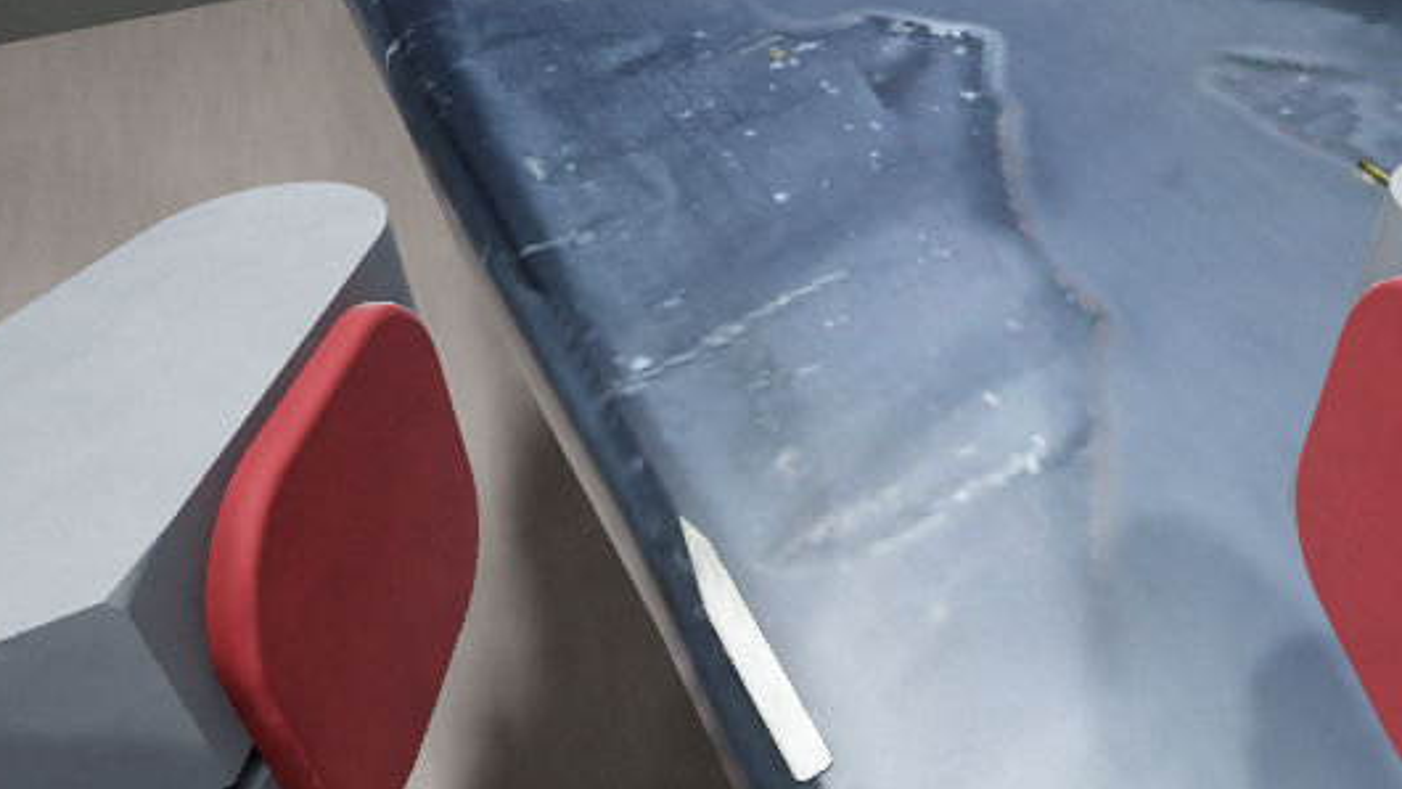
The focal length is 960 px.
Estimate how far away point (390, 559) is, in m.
0.068
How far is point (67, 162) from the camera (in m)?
1.482
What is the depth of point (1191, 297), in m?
0.148
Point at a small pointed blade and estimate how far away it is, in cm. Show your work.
Position in the image: (747, 663)
Edges: (679, 523), (817, 775)
Apparent span = √((817 − 679)² + (775 − 523)²) = 287 px
Real span ≈ 3.4 cm
Depth = focal length × real span ÷ apparent span = 960 × 3.4 ÷ 287 = 11.4 cm
